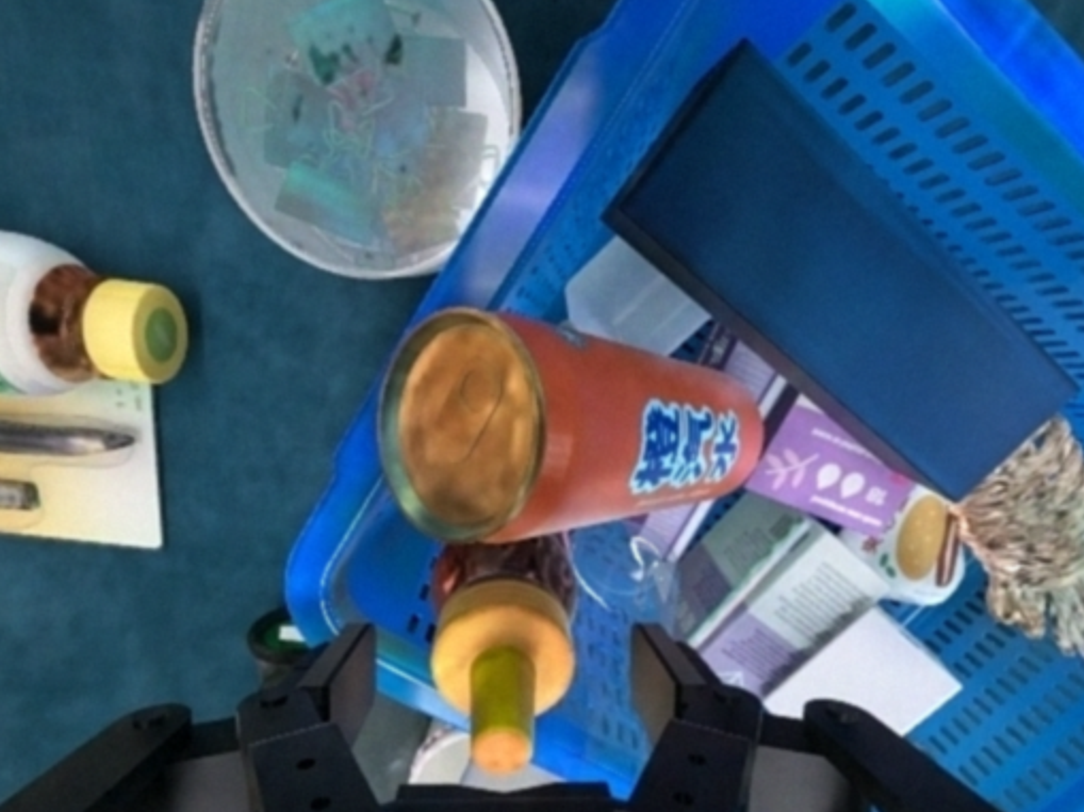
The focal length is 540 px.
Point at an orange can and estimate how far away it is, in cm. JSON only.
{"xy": [586, 435], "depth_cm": 11.7}
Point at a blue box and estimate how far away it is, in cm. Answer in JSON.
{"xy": [978, 380], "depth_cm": 17.9}
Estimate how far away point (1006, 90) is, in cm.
14.0
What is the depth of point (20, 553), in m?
0.285
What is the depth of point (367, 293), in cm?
24.8
